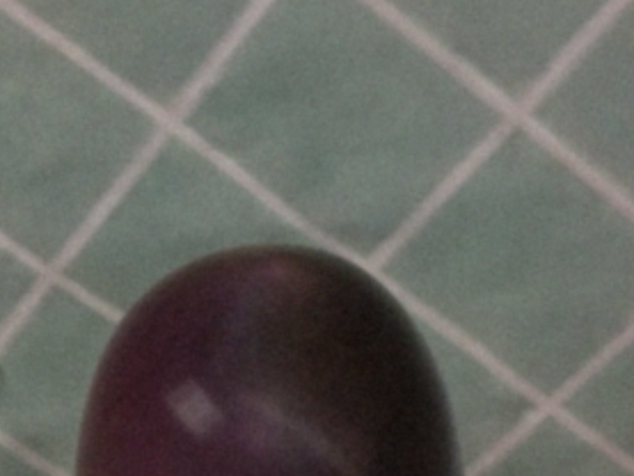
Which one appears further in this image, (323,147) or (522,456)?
(522,456)

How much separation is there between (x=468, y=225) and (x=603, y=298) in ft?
0.099

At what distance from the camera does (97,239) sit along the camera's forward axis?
0.724ft

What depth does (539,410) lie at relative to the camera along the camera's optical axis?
235mm

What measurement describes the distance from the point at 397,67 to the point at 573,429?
0.084 meters

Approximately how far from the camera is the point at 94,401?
0.115 metres

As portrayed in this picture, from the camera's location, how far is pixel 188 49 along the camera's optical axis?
0.205m

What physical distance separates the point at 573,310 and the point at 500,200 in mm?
27

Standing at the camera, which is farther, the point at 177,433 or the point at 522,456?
the point at 522,456

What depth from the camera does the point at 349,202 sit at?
0.711 feet

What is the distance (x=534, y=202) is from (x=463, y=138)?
0.018 meters

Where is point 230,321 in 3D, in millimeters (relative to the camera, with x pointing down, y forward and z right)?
(8, 108, -8)

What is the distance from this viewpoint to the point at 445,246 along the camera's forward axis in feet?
0.722

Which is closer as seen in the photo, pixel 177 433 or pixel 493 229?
pixel 177 433

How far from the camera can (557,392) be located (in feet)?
0.764

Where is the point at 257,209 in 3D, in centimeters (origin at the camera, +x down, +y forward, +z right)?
(-0.5, 21.8, -1.1)

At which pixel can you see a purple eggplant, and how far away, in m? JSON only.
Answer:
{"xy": [259, 378], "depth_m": 0.105}

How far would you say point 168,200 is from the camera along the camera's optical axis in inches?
8.55
